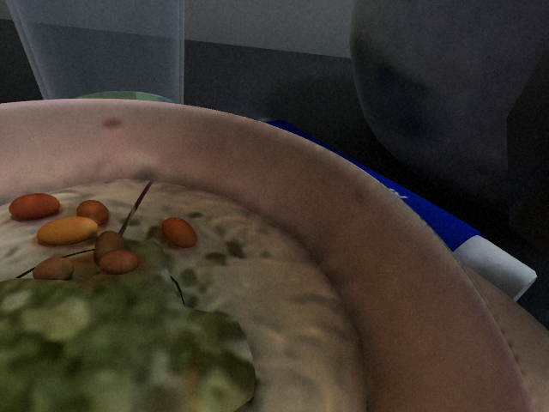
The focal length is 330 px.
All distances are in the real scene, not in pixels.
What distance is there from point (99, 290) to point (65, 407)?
0.072 feet

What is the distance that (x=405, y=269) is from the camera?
80 millimetres

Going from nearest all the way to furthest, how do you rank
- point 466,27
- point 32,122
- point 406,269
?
point 406,269
point 32,122
point 466,27

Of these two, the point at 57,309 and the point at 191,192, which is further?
the point at 191,192

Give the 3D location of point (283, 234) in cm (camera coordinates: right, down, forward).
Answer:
(0.3, 0.9, 10.8)

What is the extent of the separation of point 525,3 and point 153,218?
0.144 meters

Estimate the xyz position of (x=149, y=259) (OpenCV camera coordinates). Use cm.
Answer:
(-2.9, 1.3, 7.8)

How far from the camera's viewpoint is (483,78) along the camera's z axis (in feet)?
0.435

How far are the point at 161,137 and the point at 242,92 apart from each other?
0.625ft

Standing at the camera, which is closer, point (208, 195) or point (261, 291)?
point (261, 291)

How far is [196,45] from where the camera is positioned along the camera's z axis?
40.0 cm

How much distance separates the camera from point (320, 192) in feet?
0.342

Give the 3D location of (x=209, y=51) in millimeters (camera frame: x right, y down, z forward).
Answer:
(-75, -178, 384)

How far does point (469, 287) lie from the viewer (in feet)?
0.215

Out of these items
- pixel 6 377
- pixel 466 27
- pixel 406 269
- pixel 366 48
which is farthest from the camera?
pixel 366 48

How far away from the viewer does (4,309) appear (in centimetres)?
6.3

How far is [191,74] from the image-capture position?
1.034 ft

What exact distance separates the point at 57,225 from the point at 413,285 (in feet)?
0.291

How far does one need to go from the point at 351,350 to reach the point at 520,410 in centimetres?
3.5

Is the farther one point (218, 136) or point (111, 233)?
point (218, 136)

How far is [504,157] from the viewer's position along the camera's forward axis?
5.79 inches

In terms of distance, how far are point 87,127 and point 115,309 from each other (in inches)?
2.94

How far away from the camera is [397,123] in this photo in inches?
7.17
